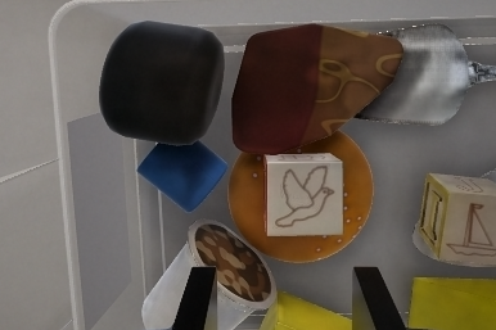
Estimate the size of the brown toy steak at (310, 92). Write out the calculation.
True size ≈ 6.0 cm
Edges: (236, 80), (368, 103)
Apparent size = √((368 − 236)² + (103 − 80)²) = 134 px
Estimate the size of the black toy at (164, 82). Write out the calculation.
True size ≈ 5.0 cm
Edges: (101, 72), (220, 92)
Apparent size = √((220 − 101)² + (92 − 72)²) = 121 px
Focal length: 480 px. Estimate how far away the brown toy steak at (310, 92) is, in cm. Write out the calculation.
Depth = focal length × true size / apparent size = 480 × 6.0 / 134 = 21.5 cm
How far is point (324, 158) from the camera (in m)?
0.199
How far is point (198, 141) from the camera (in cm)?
21.6
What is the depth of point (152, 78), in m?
0.179
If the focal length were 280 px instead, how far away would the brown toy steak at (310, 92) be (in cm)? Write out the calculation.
Depth = focal length × true size / apparent size = 280 × 6.0 / 134 = 12.5 cm
